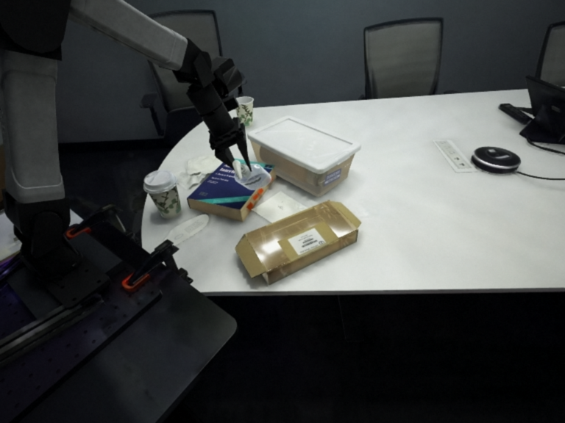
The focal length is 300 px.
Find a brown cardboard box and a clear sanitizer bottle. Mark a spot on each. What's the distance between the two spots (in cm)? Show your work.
Brown cardboard box: at (290, 236), depth: about 70.9 cm
Clear sanitizer bottle: at (263, 179), depth: about 75.3 cm
Offset in the image plane: about 15.7 cm
Depth offset = 75.3 - 70.9 = 4.4 cm
Straight-line distance = sqrt(offset in the image plane^2 + depth offset^2) = sqrt(15.7^2 + 4.4^2) = 16.3 cm
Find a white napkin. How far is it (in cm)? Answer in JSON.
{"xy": [185, 175], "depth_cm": 102.4}
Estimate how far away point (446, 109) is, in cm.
134.6
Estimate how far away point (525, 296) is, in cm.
140.5
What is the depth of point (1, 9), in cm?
32.1
